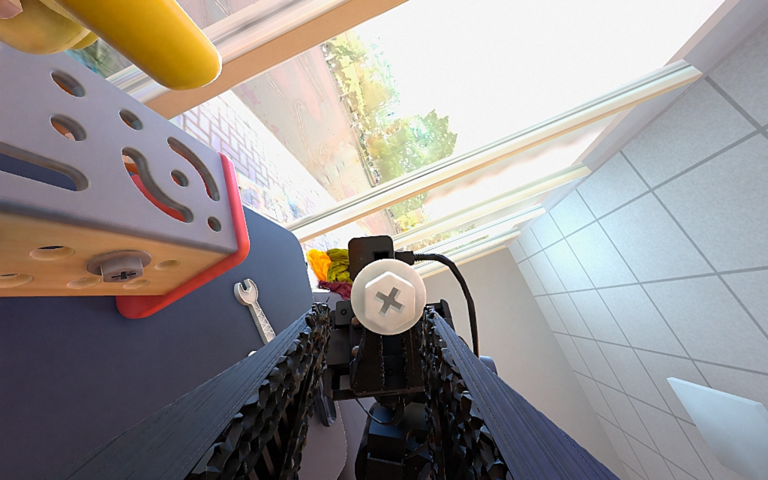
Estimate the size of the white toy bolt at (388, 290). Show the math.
Actual size ~ 3.4 cm
Edges: (388, 258), (388, 334)
Apparent size = 334 - 258 = 76 px
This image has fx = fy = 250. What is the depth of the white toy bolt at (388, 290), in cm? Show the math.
Depth = focal length * actual size / apparent size = 250 * 3.4 / 76 = 11.2 cm
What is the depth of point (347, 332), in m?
0.194
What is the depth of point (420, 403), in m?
0.267
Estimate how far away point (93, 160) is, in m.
0.158
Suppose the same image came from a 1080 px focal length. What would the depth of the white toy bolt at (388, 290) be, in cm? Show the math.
Depth = focal length * actual size / apparent size = 1080 * 3.4 / 76 = 48.3 cm
